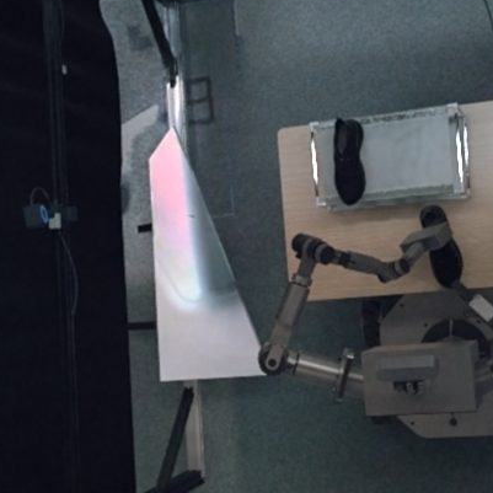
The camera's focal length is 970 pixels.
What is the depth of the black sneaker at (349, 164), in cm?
300.0
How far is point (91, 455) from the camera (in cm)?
372.1
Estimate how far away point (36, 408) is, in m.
3.405
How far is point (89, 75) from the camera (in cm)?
392.3
